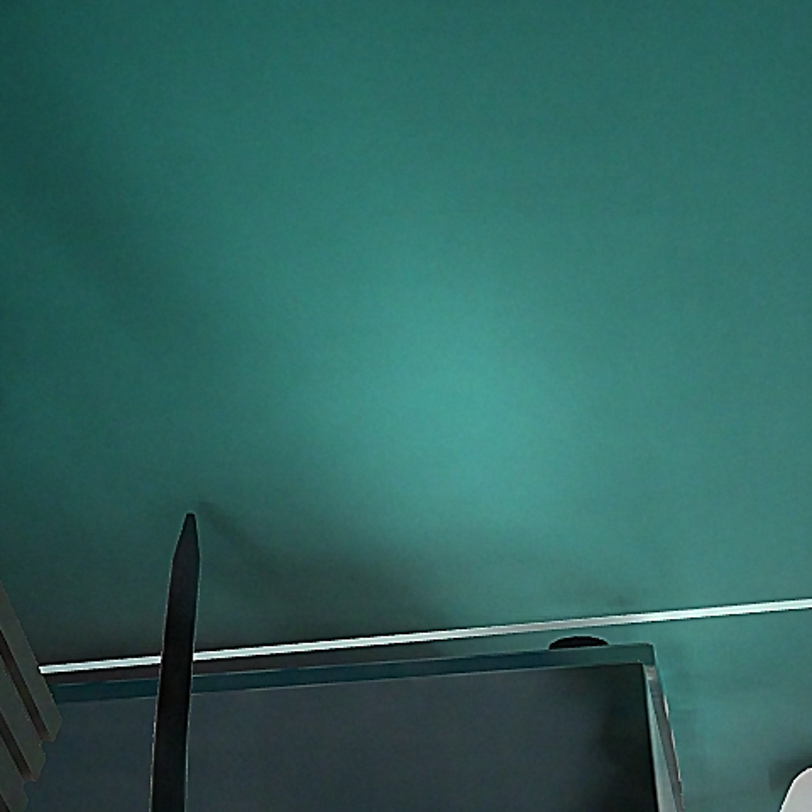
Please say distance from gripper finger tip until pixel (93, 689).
0.146 m

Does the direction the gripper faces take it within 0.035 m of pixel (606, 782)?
No

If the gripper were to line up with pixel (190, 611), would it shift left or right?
Left

